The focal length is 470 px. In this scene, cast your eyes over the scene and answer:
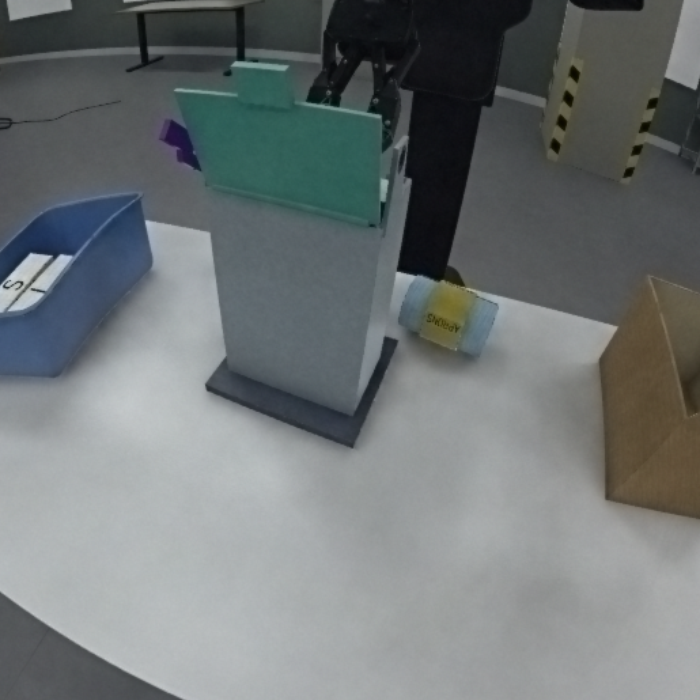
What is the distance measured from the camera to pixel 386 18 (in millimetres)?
352

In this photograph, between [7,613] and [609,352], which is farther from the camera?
[7,613]

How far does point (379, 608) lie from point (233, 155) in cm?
38.6

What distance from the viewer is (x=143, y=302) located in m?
0.596

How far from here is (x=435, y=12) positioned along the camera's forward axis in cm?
58.6

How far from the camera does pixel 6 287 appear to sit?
0.489 meters

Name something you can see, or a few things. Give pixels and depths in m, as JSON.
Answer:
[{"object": "empty small box", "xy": [41, 264], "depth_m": 0.526}, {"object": "blue bin", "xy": [33, 330], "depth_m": 0.430}, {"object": "dispenser box", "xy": [306, 356], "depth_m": 0.448}, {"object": "apron roll", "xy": [476, 318], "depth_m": 0.534}]

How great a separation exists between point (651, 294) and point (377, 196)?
1.238ft

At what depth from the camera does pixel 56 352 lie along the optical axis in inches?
18.48

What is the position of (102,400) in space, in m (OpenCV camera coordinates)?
(-0.281, 0.062, 0.481)

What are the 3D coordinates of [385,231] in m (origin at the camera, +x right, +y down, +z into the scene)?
(0.026, -0.084, 0.325)

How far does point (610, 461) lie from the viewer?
468 millimetres

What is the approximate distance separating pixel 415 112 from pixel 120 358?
76.6cm

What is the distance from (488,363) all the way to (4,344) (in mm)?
590

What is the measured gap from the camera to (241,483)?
1.437 feet

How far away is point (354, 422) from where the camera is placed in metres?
0.484

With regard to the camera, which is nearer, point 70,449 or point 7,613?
point 70,449

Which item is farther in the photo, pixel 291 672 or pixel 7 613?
pixel 7 613
